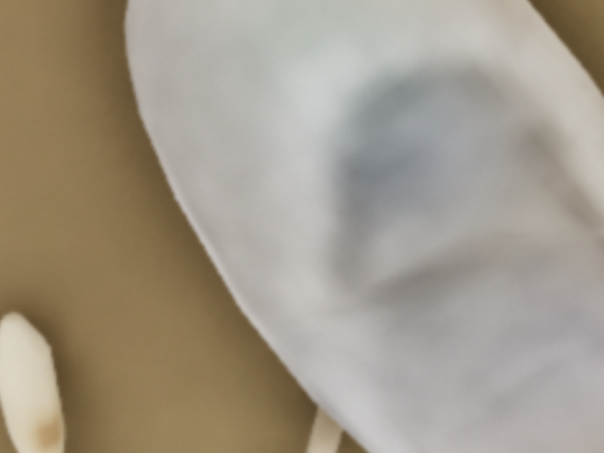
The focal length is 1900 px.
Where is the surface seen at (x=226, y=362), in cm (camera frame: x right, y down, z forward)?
(-0.6, 1.1, 15.1)

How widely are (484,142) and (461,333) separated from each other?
0.020 metres

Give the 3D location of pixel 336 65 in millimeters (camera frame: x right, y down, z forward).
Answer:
(2, -10, 120)

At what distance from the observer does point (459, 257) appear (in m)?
0.129

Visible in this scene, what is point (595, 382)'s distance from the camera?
0.455 feet

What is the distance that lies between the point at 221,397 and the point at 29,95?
0.031m

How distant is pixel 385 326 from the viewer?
13.4 cm

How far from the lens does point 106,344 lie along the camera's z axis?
0.150 m

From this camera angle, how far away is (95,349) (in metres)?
0.150

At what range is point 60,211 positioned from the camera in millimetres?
143

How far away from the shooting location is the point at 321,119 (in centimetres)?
12.1

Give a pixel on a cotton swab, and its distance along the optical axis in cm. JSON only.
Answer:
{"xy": [24, 369], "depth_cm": 14.5}

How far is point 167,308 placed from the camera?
14.8 centimetres
